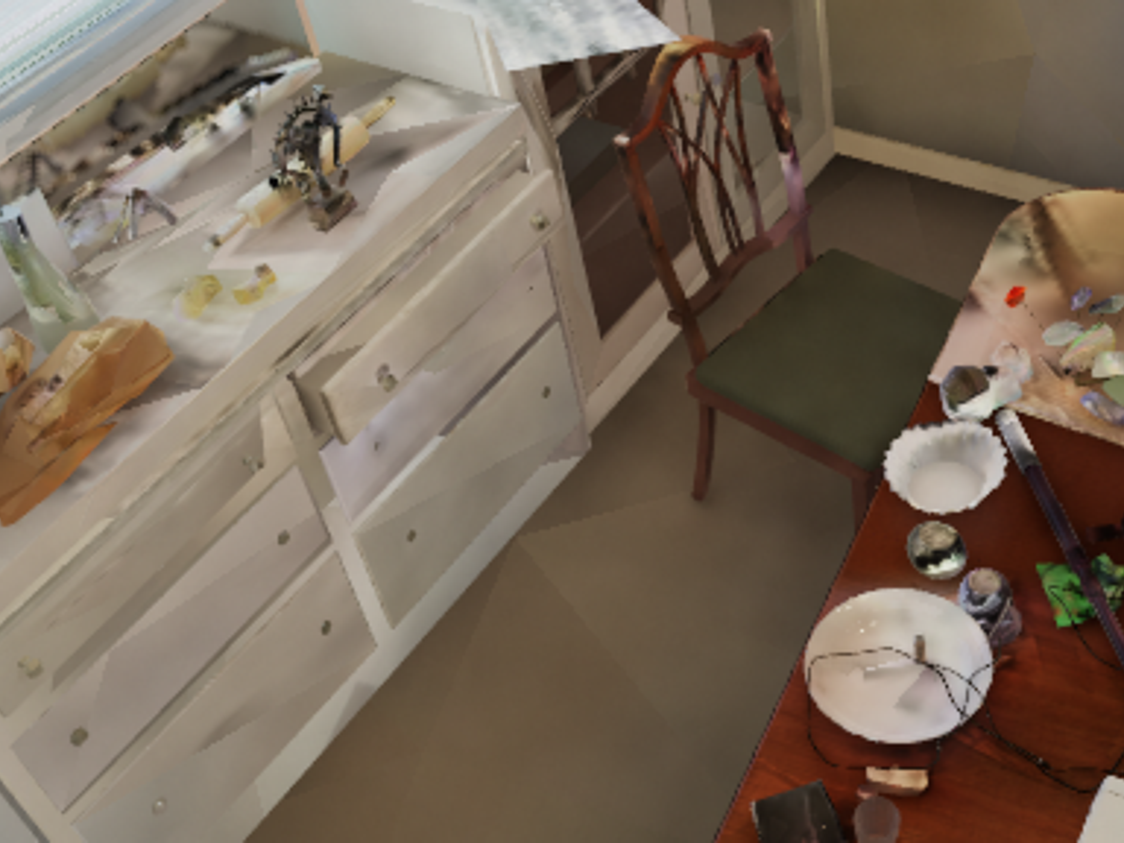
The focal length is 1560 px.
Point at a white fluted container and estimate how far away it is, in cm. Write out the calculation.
Position in the image: (914, 466)
Edge pixels: (883, 465), (1006, 465)
Apparent span = 1006 - 883 = 123 px
Actual span ≈ 15.8 cm
Distance = focal length × actual span / apparent span = 1560 × 15.8 / 123 = 200.4 cm
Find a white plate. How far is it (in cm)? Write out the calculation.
Position in the image: (873, 698)
Edge pixels: (805, 665), (992, 665)
Apparent span = 992 - 805 = 187 px
Actual span ≈ 22.0 cm
Distance = focal length × actual span / apparent span = 1560 × 22.0 / 187 = 183.5 cm
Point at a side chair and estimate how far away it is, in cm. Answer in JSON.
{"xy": [882, 329], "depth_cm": 281.8}
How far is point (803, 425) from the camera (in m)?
2.690
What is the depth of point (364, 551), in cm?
279.8
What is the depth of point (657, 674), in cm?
291.7
